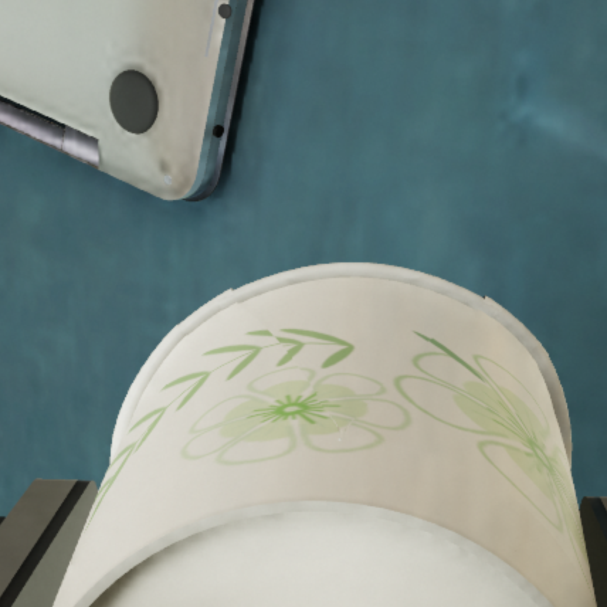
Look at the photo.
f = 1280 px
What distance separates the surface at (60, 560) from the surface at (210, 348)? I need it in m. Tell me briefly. The straight-line distance between the surface at (60, 560) and the surface at (210, 348) is 0.036m.
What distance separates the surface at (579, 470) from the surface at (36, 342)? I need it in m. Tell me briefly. The straight-line distance between the surface at (579, 470) and the surface at (36, 342) is 0.180m.
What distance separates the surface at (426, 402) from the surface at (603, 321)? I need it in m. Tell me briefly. The straight-line distance between the surface at (426, 402) and the surface at (603, 321) is 0.157m.
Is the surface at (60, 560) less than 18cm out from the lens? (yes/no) Yes.
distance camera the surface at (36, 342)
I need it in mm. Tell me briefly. The surface at (36, 342) sits 394mm from the camera.
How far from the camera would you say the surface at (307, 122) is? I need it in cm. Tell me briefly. The depth of the surface at (307, 122) is 31.9cm.
